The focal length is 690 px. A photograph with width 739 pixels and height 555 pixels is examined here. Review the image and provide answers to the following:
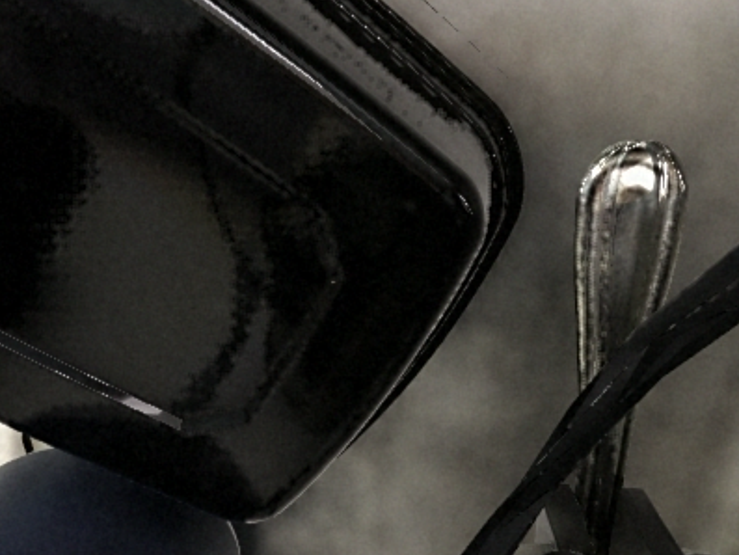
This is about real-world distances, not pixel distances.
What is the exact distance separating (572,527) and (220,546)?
126 mm

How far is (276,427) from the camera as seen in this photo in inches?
6.56

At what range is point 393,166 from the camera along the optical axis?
14.5cm

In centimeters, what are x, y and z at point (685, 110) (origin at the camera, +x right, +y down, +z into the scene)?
(8.5, -4.4, 17.9)

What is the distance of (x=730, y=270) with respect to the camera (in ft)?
0.284

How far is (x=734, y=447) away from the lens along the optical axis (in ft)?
0.677

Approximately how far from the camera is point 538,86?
182 millimetres

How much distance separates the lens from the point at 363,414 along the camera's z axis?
165 millimetres

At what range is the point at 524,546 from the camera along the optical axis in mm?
131

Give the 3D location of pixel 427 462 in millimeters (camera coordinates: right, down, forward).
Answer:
(19, 62, 222)

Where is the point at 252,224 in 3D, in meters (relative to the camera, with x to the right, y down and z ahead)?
(-0.023, -0.010, 0.154)

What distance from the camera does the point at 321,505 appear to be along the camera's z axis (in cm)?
23.1

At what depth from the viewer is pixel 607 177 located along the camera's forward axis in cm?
13.0
